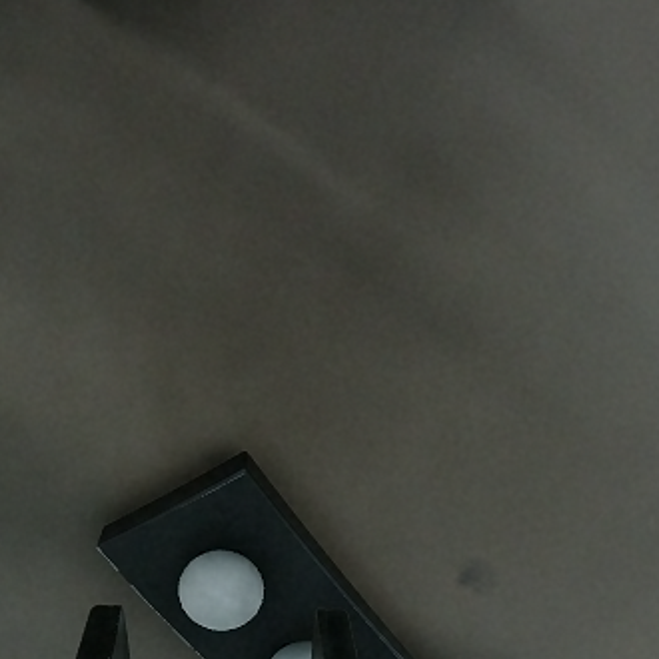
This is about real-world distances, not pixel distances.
- dist the point at column 368, row 572 to the point at column 374, row 414: 5 cm
- real distance the point at column 418, row 542 to the point at column 0, row 66: 16 cm
- the point at column 176, row 58/the point at column 374, row 414 closer to camera: the point at column 176, row 58
